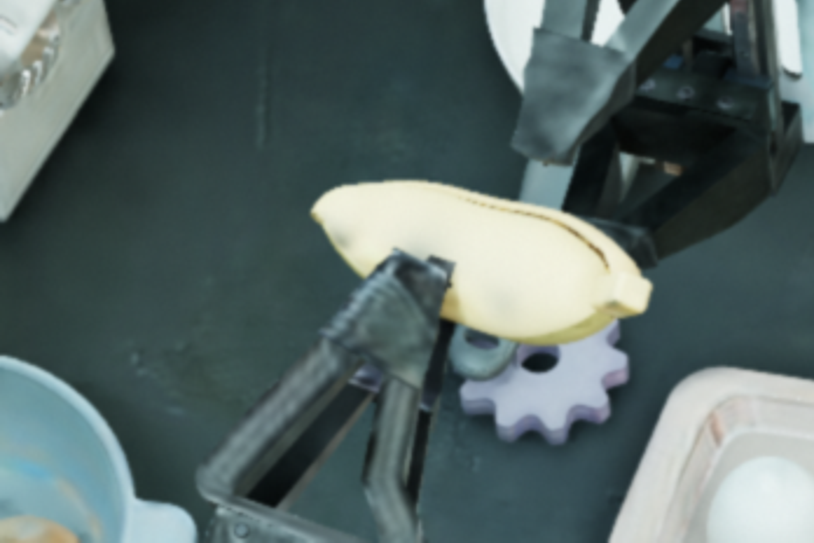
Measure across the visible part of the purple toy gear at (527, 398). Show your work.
Physical span ~ 5.1 cm
Edge pixels: (469, 414), (629, 370)
Span in pixels = sqrt((629 - 469)**2 + (414 - 370)**2) = 166 px
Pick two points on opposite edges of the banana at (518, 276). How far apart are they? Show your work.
Physical span ~ 8.2 cm
Edge pixels: (325, 225), (645, 310)
Span in pixels = sqrt((645 - 325)**2 + (310 - 225)**2) = 331 px
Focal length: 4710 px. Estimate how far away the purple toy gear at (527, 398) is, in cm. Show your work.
Depth = focal length * physical span / span in pixels = 4710 * 5.1 / 166 = 144.7 cm
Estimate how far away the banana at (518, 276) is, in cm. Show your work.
Depth = focal length * physical span / span in pixels = 4710 * 8.2 / 331 = 116.7 cm
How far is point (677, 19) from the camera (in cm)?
115.2
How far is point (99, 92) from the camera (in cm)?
151.6
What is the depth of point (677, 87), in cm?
123.1
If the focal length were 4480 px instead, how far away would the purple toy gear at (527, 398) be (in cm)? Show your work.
Depth = focal length * physical span / span in pixels = 4480 * 5.1 / 166 = 137.6 cm
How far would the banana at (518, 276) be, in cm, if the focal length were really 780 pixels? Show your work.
Depth = focal length * physical span / span in pixels = 780 * 8.2 / 331 = 19.3 cm
